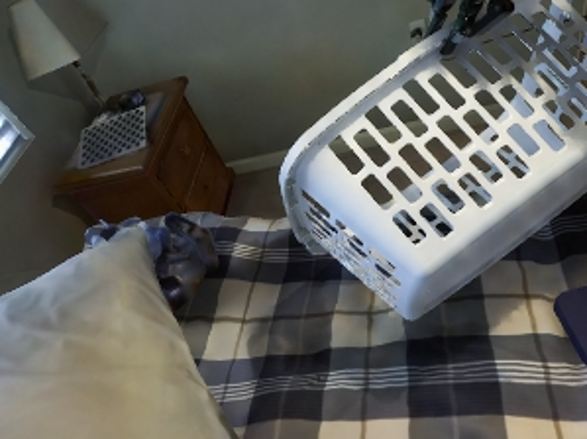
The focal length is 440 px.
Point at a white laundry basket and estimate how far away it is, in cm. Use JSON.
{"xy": [501, 220], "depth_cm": 58.7}
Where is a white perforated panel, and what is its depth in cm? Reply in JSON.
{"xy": [112, 134], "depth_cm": 179.3}
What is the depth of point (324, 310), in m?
0.958
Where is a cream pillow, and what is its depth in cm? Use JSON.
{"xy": [38, 385], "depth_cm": 78.8}
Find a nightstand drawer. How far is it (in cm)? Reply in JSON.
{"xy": [185, 146], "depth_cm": 197.0}
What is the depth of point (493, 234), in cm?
65.0
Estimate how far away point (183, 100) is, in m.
2.079
